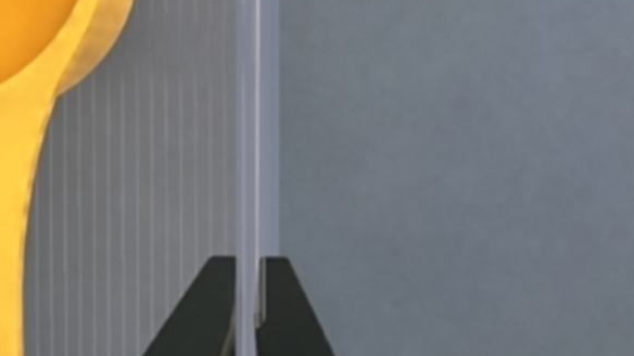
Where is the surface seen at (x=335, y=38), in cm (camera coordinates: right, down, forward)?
(0.5, -3.3, 23.4)

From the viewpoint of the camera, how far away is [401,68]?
0.764 feet

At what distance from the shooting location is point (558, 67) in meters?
0.23

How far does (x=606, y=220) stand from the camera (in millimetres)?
229

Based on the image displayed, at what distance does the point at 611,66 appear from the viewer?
0.750 ft

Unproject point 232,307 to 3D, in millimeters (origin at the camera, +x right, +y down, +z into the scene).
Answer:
(-10, 16, 121)

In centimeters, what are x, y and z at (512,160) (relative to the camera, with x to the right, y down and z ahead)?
(4.6, -0.4, 23.0)

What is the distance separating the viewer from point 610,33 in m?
0.23

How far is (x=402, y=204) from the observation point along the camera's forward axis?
0.764 ft

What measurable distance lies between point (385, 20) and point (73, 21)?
0.09m

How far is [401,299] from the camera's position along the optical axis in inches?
9.17

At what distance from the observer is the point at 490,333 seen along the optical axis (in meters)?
0.23

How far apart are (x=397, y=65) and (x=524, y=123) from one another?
33mm

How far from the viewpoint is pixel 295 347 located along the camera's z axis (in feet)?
0.37

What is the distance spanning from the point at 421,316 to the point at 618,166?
0.06 meters
